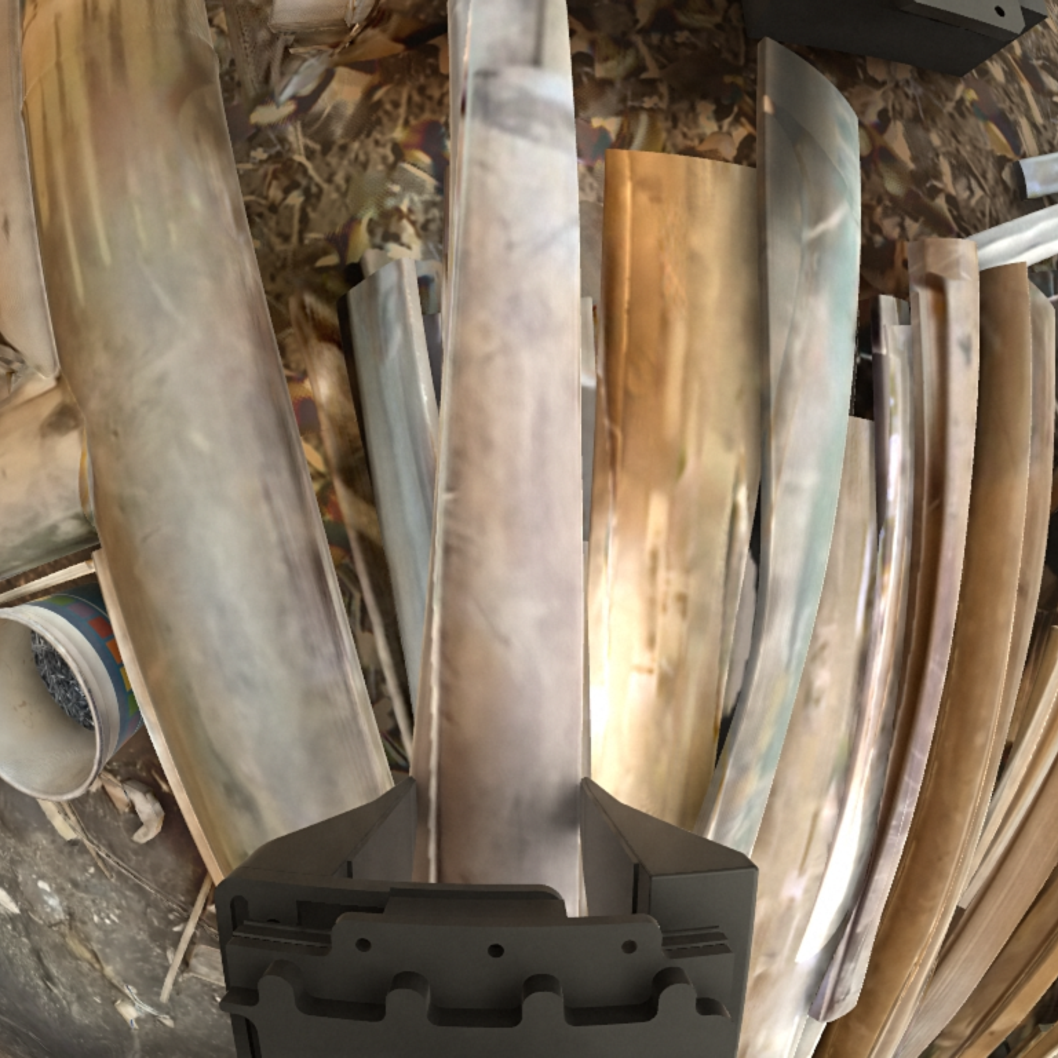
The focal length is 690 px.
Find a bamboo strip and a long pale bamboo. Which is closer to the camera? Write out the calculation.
Bamboo strip: at (937, 546), depth ≈ 26.1 cm
Long pale bamboo: at (498, 480), depth ≈ 17.2 cm
Depths: 17.2 < 26.1
Closer: long pale bamboo
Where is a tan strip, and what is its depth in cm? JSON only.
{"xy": [1024, 861], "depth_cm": 27.1}
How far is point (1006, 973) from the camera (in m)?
0.282
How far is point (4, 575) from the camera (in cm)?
27.0
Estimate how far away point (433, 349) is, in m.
0.318
